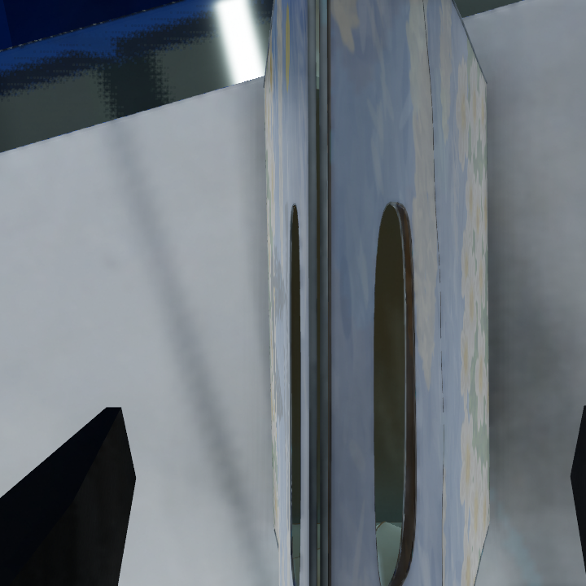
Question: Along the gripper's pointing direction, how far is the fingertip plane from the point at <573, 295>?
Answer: 12.3 cm

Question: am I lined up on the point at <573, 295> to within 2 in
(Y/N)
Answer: N

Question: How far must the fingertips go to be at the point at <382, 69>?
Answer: 4.0 cm

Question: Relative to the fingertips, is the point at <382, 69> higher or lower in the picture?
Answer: higher

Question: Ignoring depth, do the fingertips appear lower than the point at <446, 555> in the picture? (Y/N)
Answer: N

